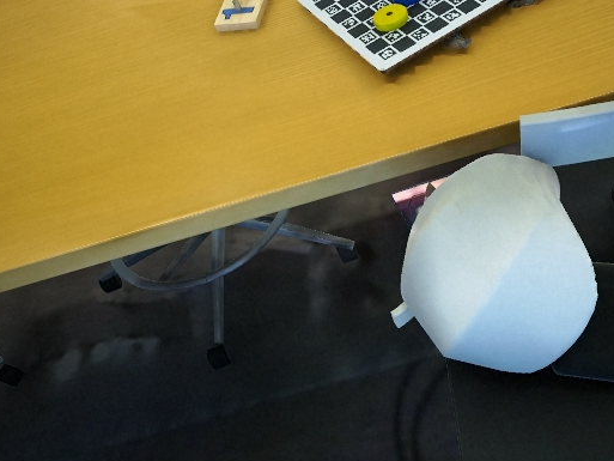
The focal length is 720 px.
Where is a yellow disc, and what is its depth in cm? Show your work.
Pixel: (395, 22)
Edges: (373, 17), (408, 17)
Size in the image = 408 − 373 = 35 px
Real size ≈ 3.7 cm
Depth = focal length × real size / size in the image = 720 × 3.7 / 35 = 76.1 cm
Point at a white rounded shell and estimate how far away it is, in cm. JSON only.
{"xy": [509, 226], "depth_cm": 39.4}
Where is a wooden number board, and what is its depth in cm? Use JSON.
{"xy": [243, 7], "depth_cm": 85.0}
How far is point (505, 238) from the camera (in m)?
0.394
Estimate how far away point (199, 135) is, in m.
0.748
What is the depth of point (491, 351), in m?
0.437
